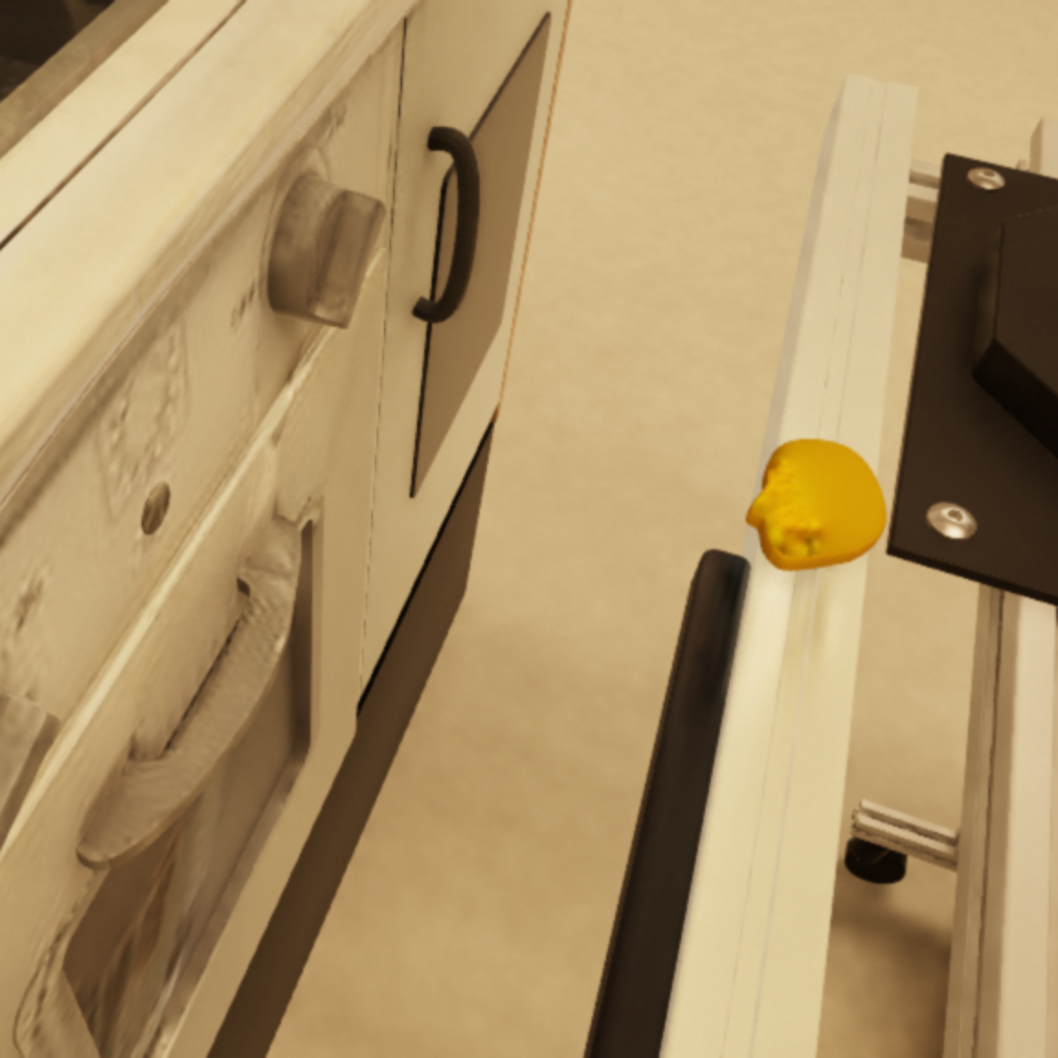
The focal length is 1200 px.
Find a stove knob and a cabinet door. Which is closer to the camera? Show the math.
Stove knob: pixel (348, 228), depth ≈ 34.1 cm
Cabinet door: pixel (445, 364), depth ≈ 60.9 cm
Comparison: 34.1 < 60.9
Closer to the camera: stove knob
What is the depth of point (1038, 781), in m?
0.20
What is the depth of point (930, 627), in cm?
104.3
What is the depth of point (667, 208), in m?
1.42
